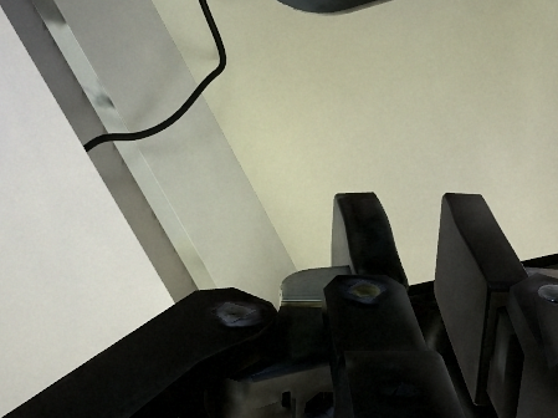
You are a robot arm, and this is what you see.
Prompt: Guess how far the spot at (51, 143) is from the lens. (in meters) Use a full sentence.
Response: From the viewpoint of this photo, the spot at (51, 143) is 0.224 m away.

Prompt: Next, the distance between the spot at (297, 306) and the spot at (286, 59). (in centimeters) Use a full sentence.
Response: The distance separating the spot at (297, 306) and the spot at (286, 59) is roughly 62.4 cm.

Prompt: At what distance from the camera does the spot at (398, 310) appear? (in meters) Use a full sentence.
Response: Measured from the camera, the spot at (398, 310) is 0.122 m away.

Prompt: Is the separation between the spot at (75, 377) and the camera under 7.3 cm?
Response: No

